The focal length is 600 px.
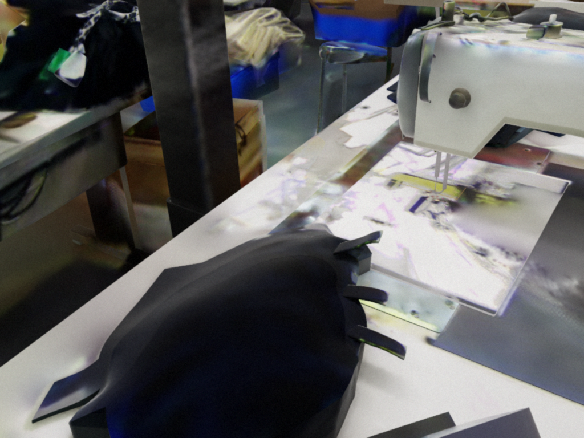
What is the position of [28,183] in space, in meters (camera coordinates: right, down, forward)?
(-0.771, -0.103, 1.756)

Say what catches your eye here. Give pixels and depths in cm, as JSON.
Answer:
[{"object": "white sewing machine", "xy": [489, 88], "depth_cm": 84.7}]

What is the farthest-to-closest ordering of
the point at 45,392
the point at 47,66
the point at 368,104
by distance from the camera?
the point at 47,66 → the point at 368,104 → the point at 45,392

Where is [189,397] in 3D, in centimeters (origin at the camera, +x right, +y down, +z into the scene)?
(-10.5, 18.4, 61.6)

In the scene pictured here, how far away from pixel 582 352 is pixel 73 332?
0.663 m

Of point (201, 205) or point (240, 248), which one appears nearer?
point (240, 248)

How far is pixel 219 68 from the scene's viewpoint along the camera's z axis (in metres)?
1.388

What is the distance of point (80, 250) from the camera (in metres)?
2.670

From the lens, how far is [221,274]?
83.8 cm

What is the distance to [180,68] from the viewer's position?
1321 mm

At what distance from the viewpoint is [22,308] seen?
2.352 metres

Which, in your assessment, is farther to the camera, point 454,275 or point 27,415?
point 454,275

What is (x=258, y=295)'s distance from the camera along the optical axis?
750mm

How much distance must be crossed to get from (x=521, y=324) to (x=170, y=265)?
1.696ft

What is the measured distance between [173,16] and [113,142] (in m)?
0.836

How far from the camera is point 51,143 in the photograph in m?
1.728

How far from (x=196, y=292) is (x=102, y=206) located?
5.894ft

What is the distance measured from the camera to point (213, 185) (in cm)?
149.4
